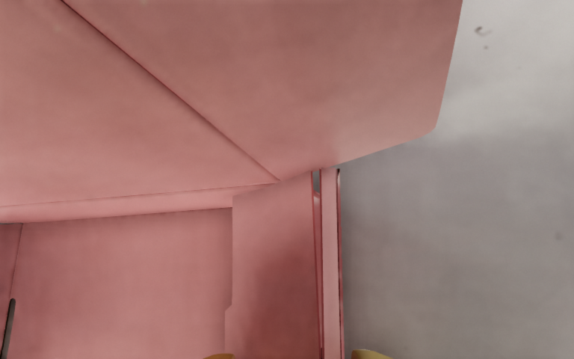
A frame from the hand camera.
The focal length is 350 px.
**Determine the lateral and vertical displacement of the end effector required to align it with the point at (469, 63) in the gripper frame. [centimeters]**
right 6.7 centimeters / up 7.3 centimeters

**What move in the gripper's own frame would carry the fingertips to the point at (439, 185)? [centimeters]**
right 5.2 centimeters / up 3.2 centimeters / forward 4.7 centimeters

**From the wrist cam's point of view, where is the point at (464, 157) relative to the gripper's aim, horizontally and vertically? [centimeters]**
right 6.1 centimeters / up 4.1 centimeters

